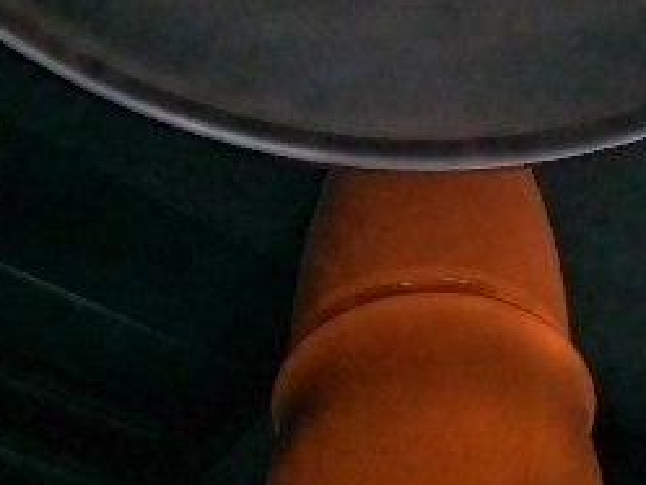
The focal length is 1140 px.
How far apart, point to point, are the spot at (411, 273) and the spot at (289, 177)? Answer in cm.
I get 4cm.
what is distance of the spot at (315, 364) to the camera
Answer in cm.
It's 13cm away.
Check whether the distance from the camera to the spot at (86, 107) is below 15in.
Yes
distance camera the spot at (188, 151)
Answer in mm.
173mm, roughly.
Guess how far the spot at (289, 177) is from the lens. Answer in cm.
Looks like 17cm.
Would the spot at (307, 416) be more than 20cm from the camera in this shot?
No
